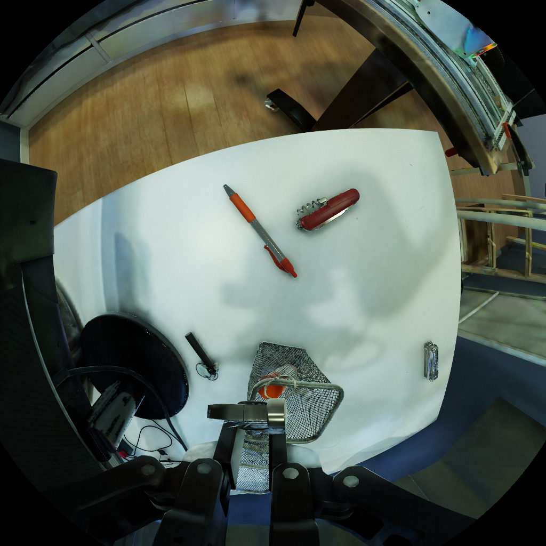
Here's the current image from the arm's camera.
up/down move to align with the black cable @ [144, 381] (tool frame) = down by 3.2 inches
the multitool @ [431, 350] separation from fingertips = 15.2 inches
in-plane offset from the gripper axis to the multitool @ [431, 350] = right by 12.0 inches, down by 3.1 inches
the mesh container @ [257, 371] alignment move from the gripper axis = left by 0.3 inches, down by 1.6 inches
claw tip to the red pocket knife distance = 9.6 inches
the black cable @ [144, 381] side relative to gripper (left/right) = left
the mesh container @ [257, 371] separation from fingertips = 5.5 inches
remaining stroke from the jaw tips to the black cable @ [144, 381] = 5.9 inches
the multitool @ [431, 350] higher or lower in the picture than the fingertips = higher
